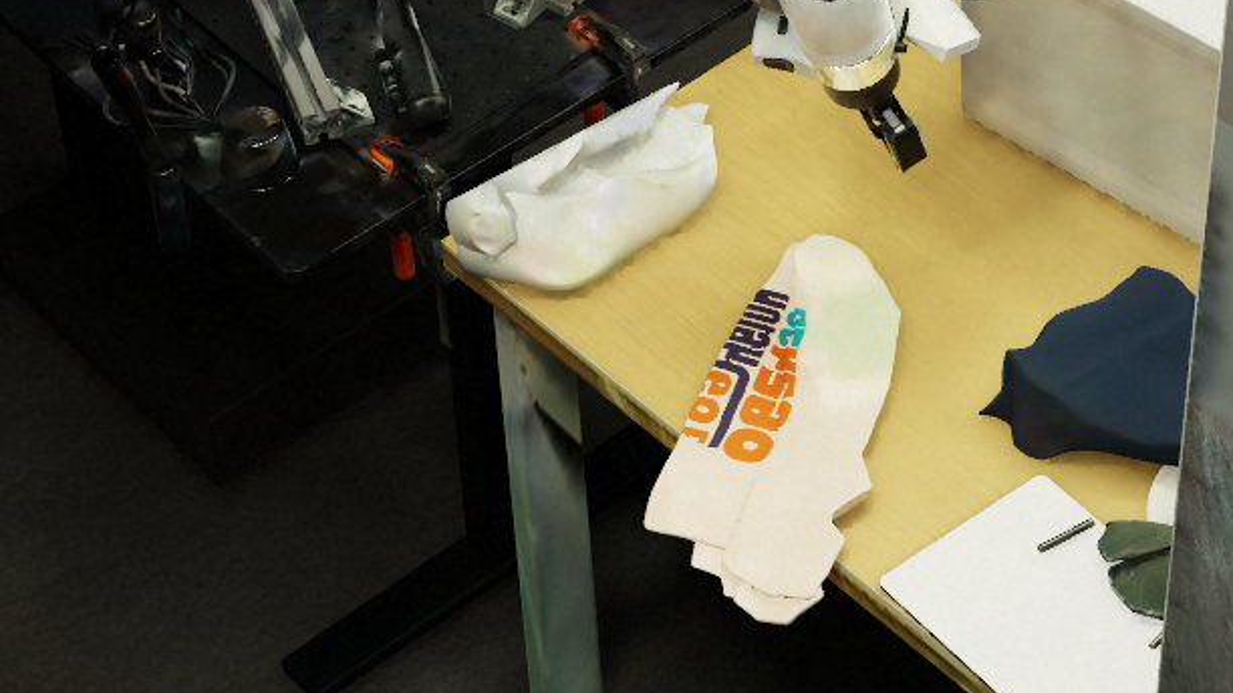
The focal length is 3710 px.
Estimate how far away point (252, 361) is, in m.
4.330
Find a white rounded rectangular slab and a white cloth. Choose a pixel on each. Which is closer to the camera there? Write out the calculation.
White rounded rectangular slab: at (1020, 623), depth ≈ 326.9 cm
White cloth: at (625, 172), depth ≈ 363.3 cm
Compare the depths: 326.9 < 363.3
Closer to the camera: white rounded rectangular slab
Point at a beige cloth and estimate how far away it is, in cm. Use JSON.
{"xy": [768, 486], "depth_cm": 337.1}
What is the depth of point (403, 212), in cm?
361.9
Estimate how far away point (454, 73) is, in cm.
372.7
